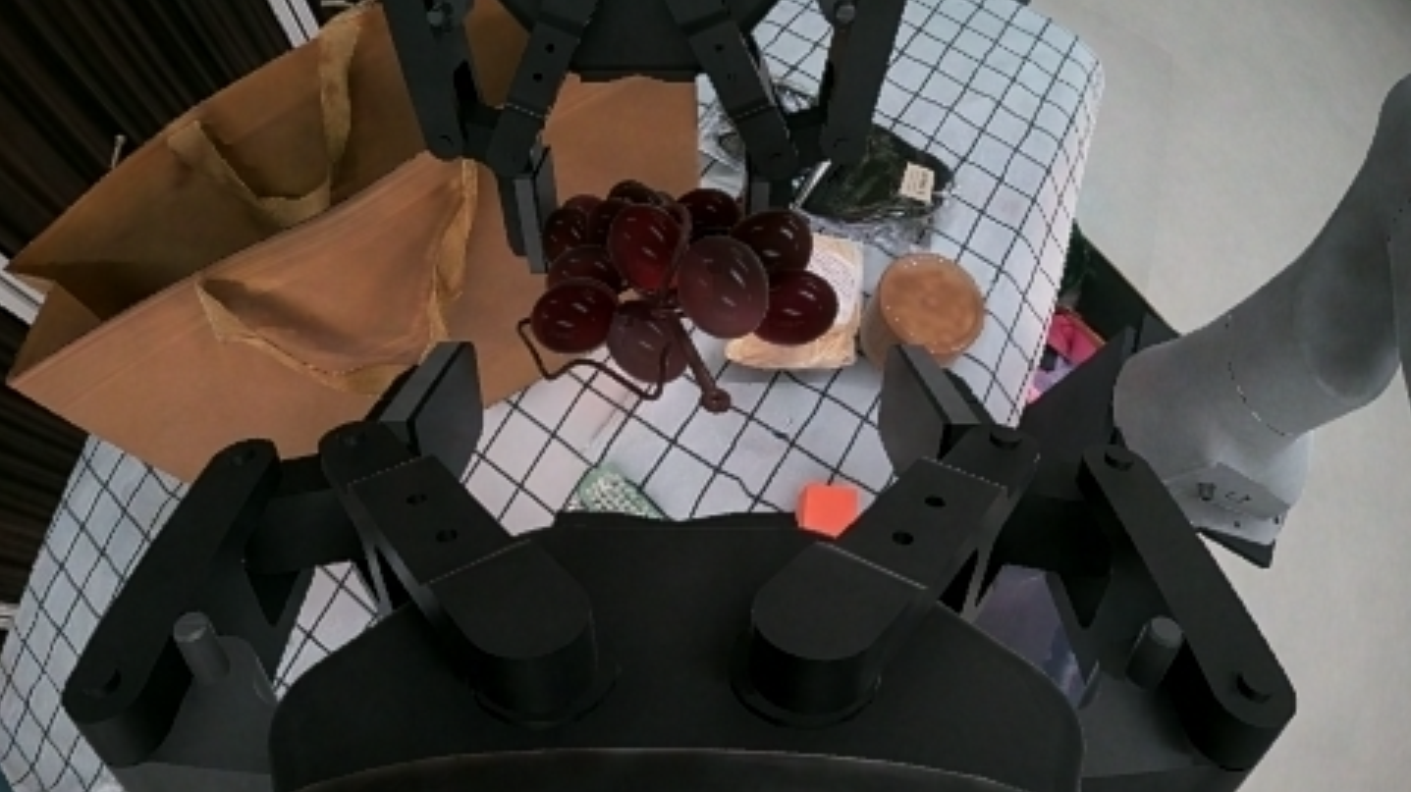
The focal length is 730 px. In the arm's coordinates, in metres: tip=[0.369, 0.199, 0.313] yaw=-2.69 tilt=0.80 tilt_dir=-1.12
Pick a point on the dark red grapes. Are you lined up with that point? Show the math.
Dark red grapes: at (770, 292)
Where the gripper would land if lowered vertically: (685, 562)
Gap right in the image ≈ 0.020 m
Gap up in the image ≈ 0.021 m
Image right, in the arm's axes = (cos(yaw), sin(yaw)) = (cos(-2.69), sin(-2.69)) = (-0.900, -0.436)
Image up, in the arm's axes = (-sin(yaw), cos(yaw)) = (0.436, -0.900)
Move = gap right × image right + gap up × image up = 0.020 × (-0.900, -0.436) + 0.021 × (0.436, -0.900) = (-0.009, -0.028) m
Target = tip + move = (0.369, 0.199) + (-0.009, -0.028) = (0.360, 0.171) m
Length of the move = √((-0.009)² + (-0.028)²) = 0.029 m
Lined up (within 0.02 m)? 0.029 ≥ 0.02, so no
